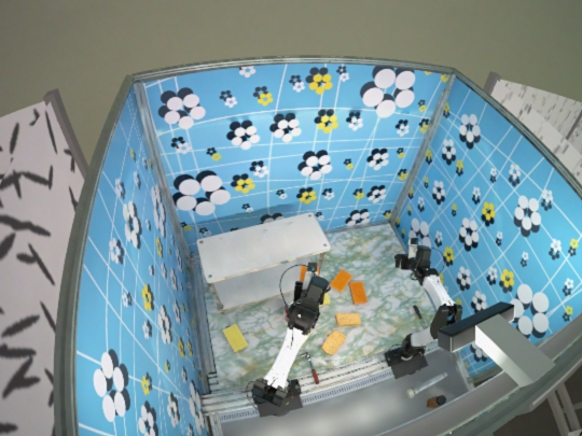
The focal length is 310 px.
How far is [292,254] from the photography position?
3.812 feet

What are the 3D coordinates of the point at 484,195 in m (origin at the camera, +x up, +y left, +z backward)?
(0.098, -0.780, -1.069)

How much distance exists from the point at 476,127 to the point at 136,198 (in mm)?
1242

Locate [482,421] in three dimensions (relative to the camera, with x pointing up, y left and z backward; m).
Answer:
(-0.251, -0.238, -0.269)

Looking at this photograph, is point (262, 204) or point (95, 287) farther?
point (262, 204)

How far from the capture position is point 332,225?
1.714 metres

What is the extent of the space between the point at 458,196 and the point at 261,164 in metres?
0.880

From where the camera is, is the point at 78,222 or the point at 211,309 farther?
the point at 211,309

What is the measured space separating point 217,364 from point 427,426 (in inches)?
42.24

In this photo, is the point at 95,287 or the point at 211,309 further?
the point at 211,309

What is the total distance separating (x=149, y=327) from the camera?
2.328 ft

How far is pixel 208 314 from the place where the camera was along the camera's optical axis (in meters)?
1.327

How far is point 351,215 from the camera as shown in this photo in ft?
5.563

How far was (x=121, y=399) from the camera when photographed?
432mm

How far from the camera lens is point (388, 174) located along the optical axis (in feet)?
4.957

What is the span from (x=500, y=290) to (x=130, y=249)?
131.5 cm

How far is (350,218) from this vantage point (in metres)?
1.707
